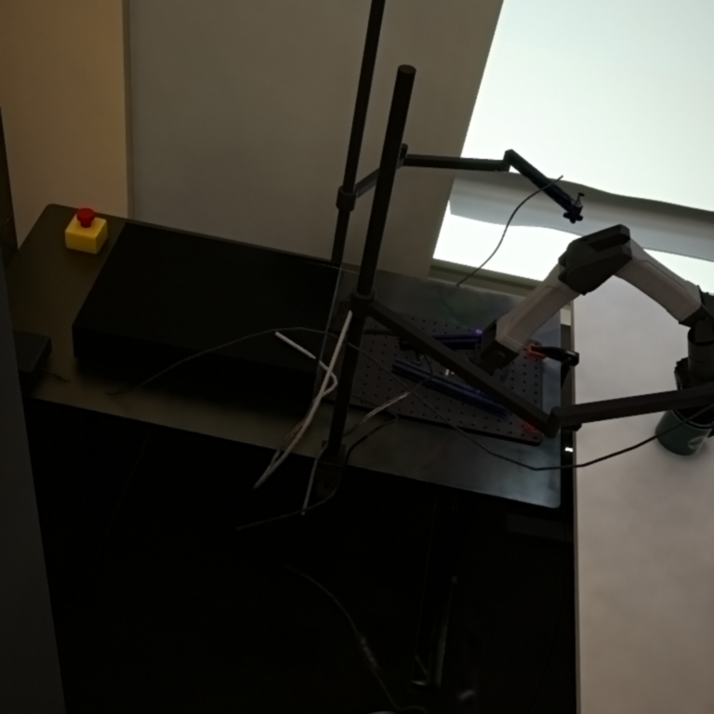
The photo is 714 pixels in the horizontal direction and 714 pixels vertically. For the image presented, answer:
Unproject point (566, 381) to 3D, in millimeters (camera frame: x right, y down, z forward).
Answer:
(620, 73, 2912)

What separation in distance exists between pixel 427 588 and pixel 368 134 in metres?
1.162

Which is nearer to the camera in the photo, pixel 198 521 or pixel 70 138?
pixel 70 138

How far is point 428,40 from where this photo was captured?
221.8 cm

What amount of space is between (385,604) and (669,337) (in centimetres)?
103.0

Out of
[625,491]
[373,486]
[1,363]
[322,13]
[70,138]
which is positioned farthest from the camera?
[373,486]

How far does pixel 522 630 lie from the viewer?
8.715 feet

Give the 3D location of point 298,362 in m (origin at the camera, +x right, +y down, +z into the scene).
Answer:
(-0.113, 0.010, 1.919)

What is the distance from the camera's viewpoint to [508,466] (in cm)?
192.3

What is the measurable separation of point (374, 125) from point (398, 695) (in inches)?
55.84

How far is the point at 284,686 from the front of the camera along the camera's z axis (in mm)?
2447

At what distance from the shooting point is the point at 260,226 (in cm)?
265.6

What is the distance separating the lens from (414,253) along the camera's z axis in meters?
2.651

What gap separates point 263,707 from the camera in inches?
94.49

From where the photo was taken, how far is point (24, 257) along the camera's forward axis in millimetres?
2143

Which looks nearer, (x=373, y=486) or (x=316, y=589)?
(x=316, y=589)

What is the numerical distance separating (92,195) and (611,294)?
135.2 centimetres
